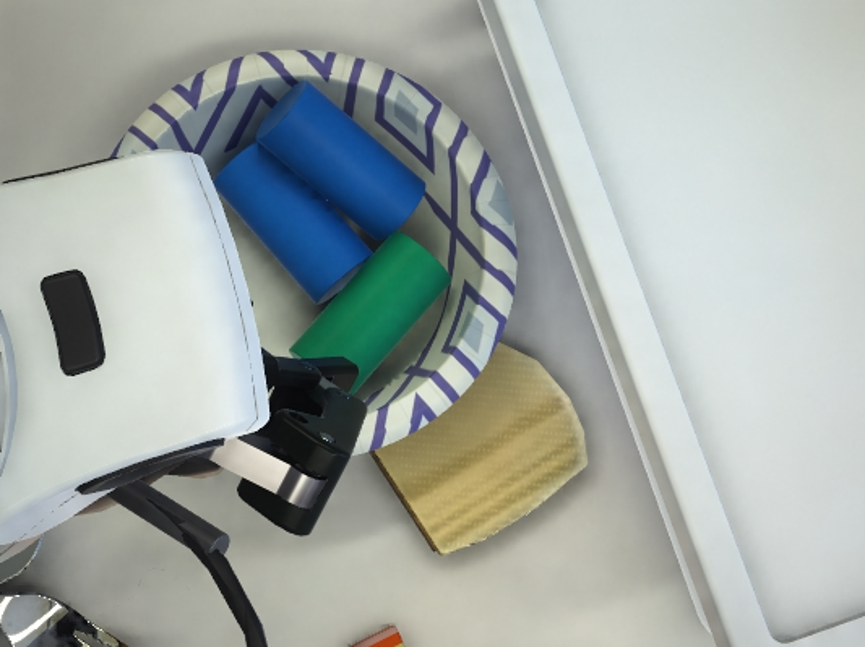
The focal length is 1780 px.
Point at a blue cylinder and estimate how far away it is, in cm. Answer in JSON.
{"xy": [351, 179], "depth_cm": 63.6}
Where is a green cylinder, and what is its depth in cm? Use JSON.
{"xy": [352, 313], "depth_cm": 63.2}
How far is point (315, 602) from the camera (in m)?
0.64
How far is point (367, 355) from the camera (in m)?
0.63
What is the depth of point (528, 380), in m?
0.66
